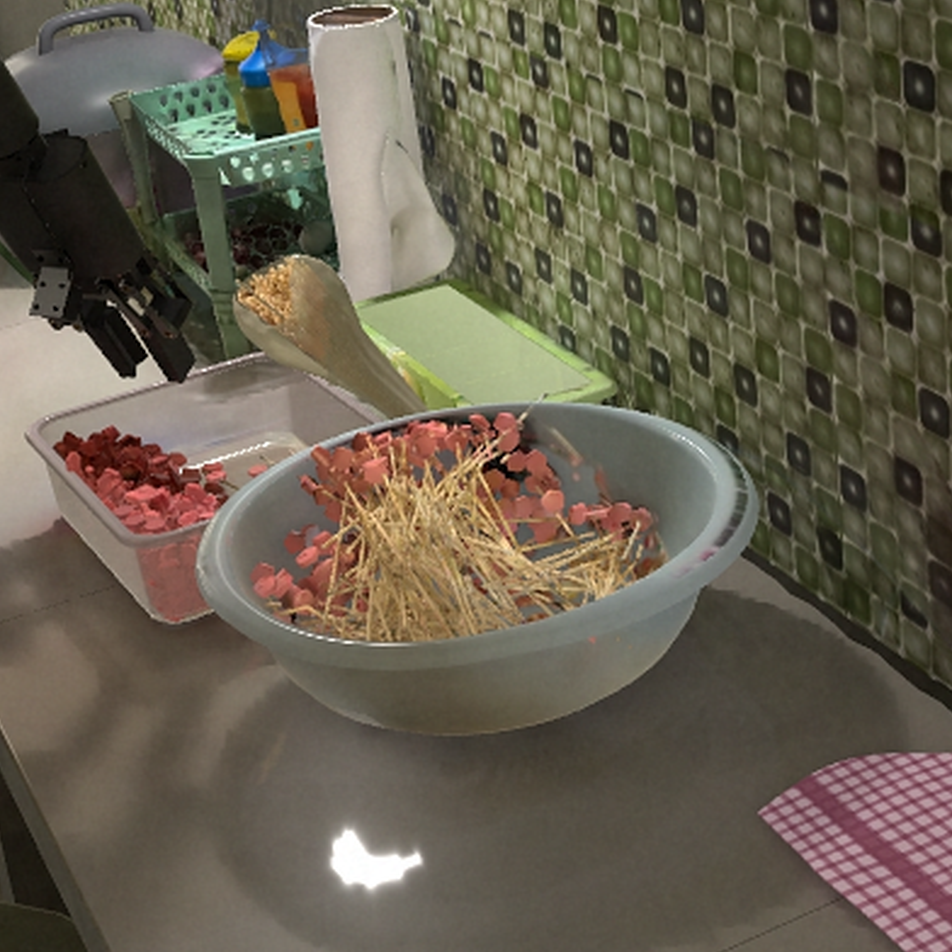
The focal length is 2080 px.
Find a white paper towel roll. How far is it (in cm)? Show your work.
Position in the image: (367, 71)
Endpoints: (362, 5), (400, 291)
Size in pixels = sqrt((400 - 362)^2 + (291 - 5)^2) = 289 px
Physical size: about 25.7 cm
Distance = focal length * physical size / size in pixels = 2080 * 25.7 / 289 = 185.0 cm
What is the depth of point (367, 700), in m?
1.245
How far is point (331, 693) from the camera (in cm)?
126.0
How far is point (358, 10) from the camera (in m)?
1.852
